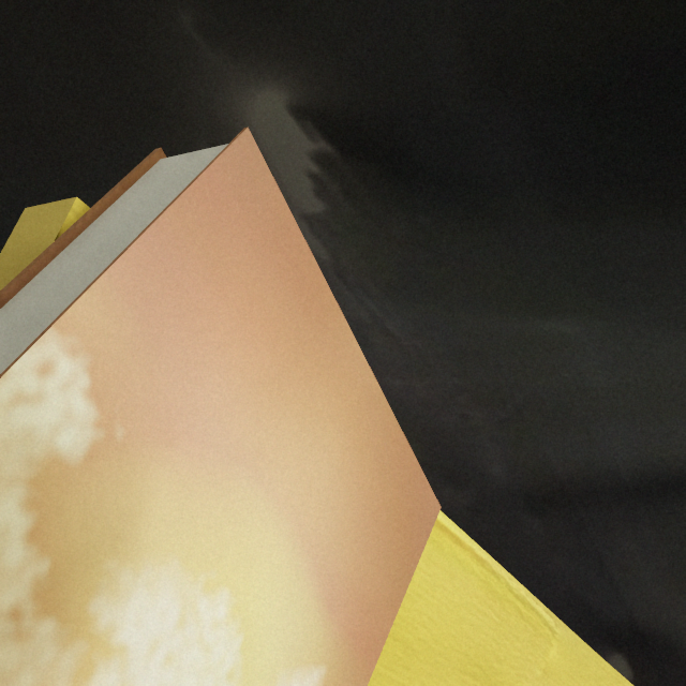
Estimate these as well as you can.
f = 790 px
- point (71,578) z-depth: 18 cm
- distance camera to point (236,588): 22 cm
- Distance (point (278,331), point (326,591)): 9 cm
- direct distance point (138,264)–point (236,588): 9 cm
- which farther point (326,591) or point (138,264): point (326,591)
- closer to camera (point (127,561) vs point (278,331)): point (127,561)
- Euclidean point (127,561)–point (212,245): 8 cm
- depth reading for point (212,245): 22 cm
